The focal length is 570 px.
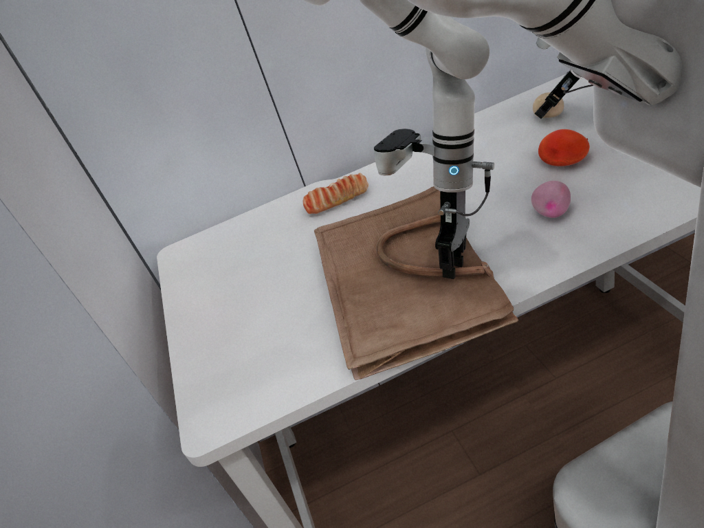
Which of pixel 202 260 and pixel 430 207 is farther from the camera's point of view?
pixel 202 260

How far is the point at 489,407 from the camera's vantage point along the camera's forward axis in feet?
5.24

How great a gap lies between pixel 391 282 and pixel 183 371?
0.38 metres

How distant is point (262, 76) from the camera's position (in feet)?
3.79

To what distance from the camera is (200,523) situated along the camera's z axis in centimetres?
109.2

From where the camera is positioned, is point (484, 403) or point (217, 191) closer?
point (217, 191)

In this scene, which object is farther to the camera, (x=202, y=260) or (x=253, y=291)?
(x=202, y=260)

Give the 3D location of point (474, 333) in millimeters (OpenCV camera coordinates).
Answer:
(179, 103, 833)

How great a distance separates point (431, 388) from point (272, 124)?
92.3cm

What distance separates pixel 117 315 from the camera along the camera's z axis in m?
0.97

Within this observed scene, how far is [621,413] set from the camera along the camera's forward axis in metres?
1.48

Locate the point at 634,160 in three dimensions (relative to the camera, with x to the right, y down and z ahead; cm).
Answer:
(52.5, -19.2, 105.4)

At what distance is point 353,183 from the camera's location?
119.9 centimetres

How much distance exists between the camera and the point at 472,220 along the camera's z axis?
104.6 cm

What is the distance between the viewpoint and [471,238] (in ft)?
3.30

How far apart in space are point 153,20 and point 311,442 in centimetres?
118.1

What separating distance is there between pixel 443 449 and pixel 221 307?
0.81m

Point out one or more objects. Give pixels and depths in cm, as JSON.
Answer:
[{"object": "red round fruit", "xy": [562, 154], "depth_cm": 107.6}, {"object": "striped bread", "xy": [328, 195], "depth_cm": 119.0}, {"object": "pink round fruit", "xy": [550, 195], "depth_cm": 96.3}, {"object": "brown handbag", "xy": [405, 295], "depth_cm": 91.0}]
